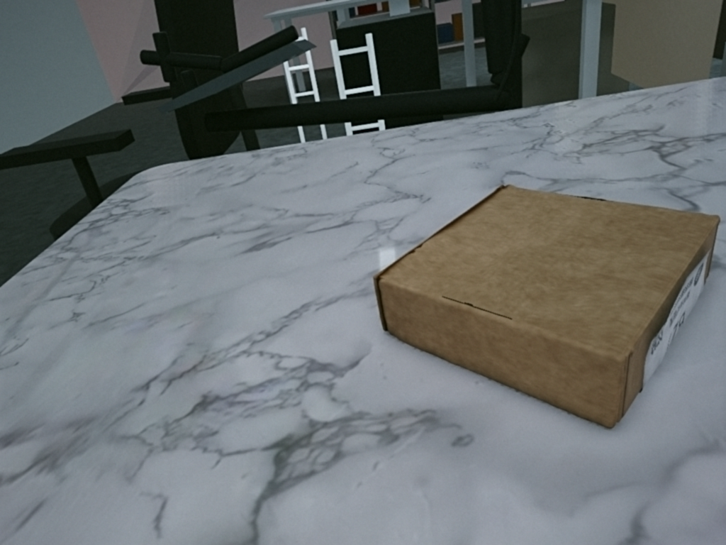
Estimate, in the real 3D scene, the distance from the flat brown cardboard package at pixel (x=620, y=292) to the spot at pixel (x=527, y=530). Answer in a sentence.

In the real scene, the flat brown cardboard package at pixel (x=620, y=292) and the spot at pixel (x=527, y=530) are separated by 89 mm, point to point.

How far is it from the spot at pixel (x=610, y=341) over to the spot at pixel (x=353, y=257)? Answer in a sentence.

The segment joining the spot at pixel (x=610, y=341) and the spot at pixel (x=353, y=257) has a length of 173 mm.

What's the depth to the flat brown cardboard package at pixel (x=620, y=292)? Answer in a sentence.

The distance between the lens and the flat brown cardboard package at pixel (x=620, y=292) is 185 mm.

